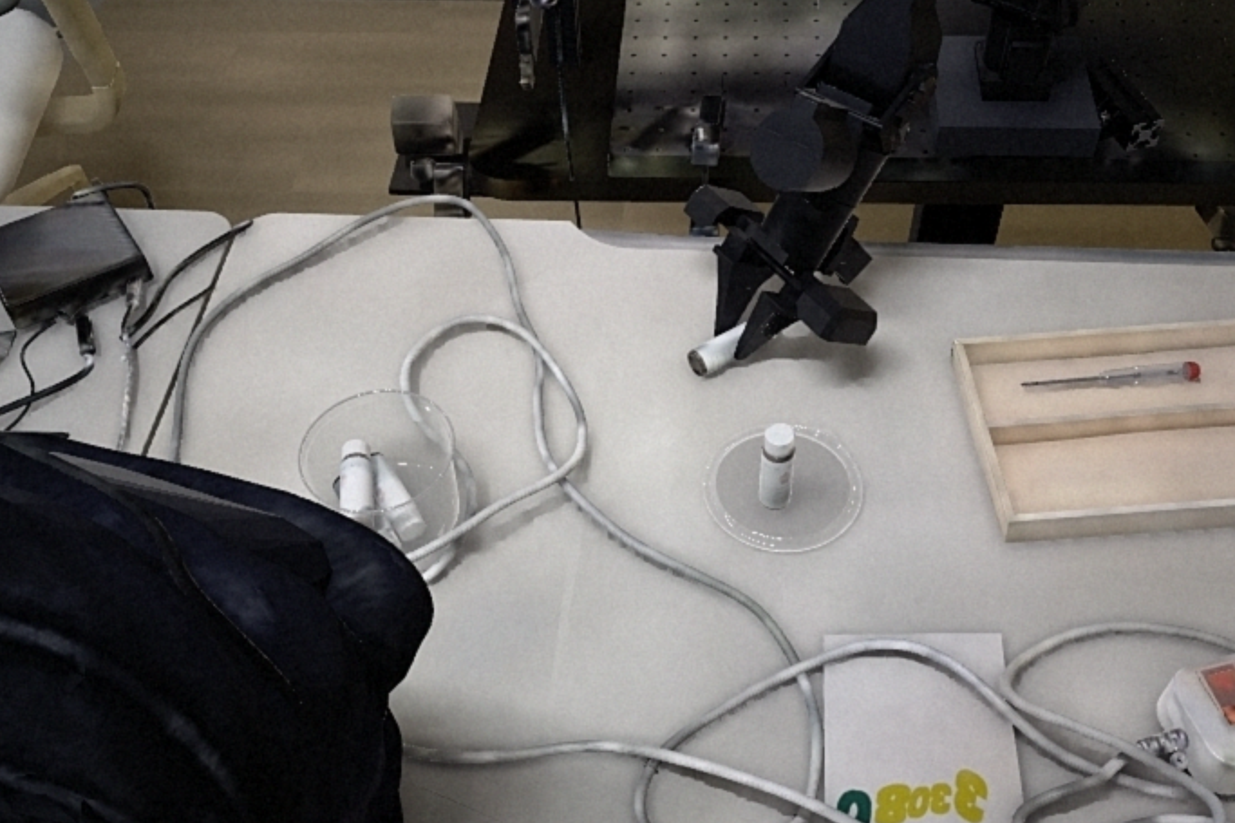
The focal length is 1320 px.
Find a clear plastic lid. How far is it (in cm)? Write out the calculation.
Location: (733, 507)
Endpoints: (702, 487), (862, 487)
Span in pixels = 862 − 702 = 160 px
Actual span ≈ 12.2 cm
Distance from the camera = focal length × actual span ÷ span in pixels = 1320 × 12.2 ÷ 160 = 100.6 cm
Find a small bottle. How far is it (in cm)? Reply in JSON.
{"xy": [713, 355], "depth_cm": 107.3}
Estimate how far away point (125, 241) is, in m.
1.179
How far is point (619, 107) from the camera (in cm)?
126.8
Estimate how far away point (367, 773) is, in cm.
60.0
